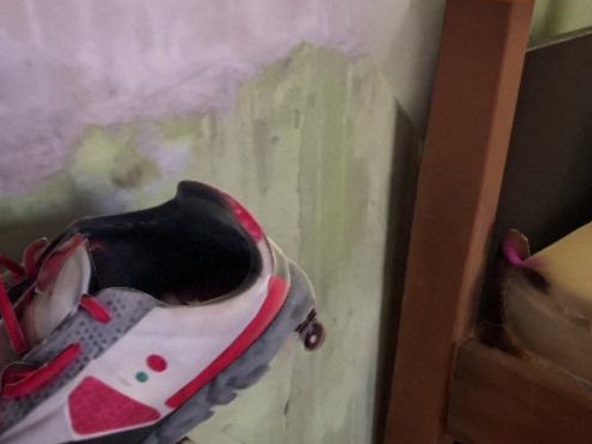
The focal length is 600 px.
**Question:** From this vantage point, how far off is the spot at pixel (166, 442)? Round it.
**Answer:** 0.31 metres from the camera.

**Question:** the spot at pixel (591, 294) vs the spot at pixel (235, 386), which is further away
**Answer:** That would be the spot at pixel (591, 294).

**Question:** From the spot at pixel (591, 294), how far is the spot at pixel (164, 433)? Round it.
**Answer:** Estimated: 0.57 metres.

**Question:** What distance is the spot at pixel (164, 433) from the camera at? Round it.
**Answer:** It's roughly 0.31 metres from the lens.

